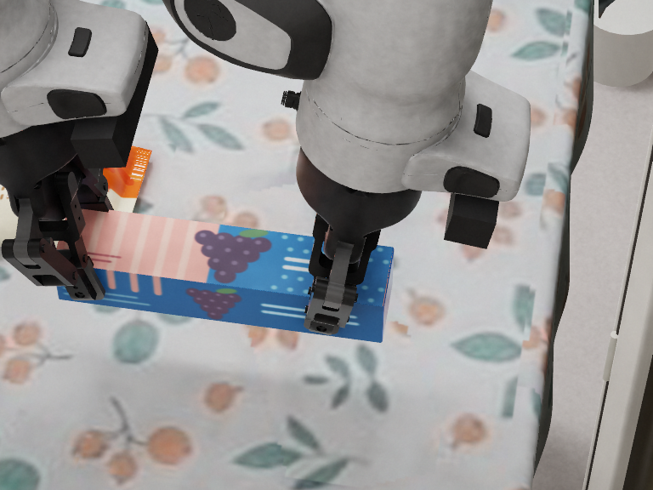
* **the spot at column 153, row 270 distance from viewpoint (meters):** 1.33
* **d(the spot at column 140, row 270, the spot at column 474, row 417) (meters):** 0.24
* **the spot at column 69, row 140 distance from lens (meters):** 1.24
